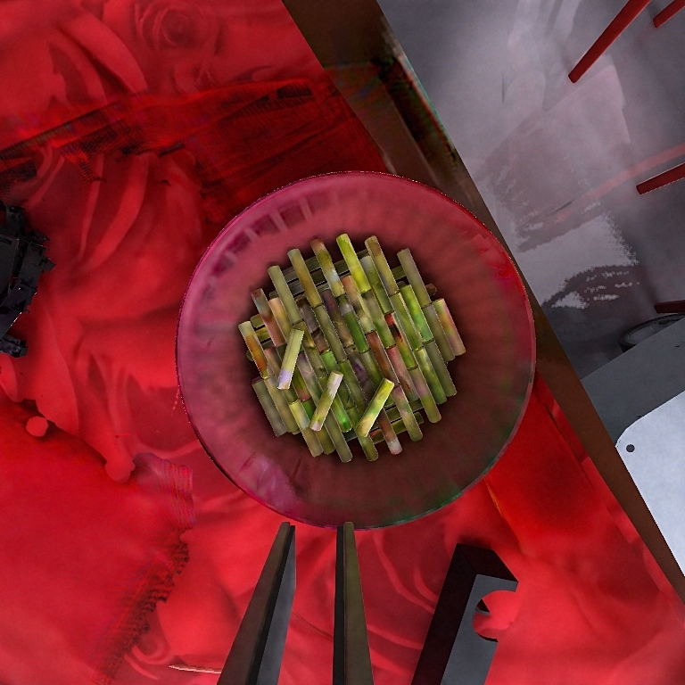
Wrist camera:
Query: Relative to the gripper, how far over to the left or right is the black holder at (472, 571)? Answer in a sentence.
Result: Seen from the wrist camera, the black holder at (472, 571) is offset from the fingertips by 9.3 cm to the right.
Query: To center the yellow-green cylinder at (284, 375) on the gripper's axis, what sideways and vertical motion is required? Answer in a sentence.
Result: Centering the claw on the yellow-green cylinder at (284, 375) means moving it 2.2 cm to the left and 7.4 cm up.
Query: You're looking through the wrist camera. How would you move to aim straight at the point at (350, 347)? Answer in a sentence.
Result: To line the gripper up with the point at (350, 347), it should move 1.6 cm to the right and 9.1 cm up.
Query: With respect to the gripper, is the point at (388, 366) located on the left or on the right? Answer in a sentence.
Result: Relative to the end effector, the point at (388, 366) falls on the right.
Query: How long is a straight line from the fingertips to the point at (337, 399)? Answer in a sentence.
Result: Measured from the fingertips, the point at (337, 399) is 7.5 cm away.
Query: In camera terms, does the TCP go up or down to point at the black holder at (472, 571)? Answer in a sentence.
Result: In the gripper's camera frame, the direction toward the black holder at (472, 571) is down.
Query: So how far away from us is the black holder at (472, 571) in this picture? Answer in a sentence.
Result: The black holder at (472, 571) has a depth from the camera of 15.8 cm.
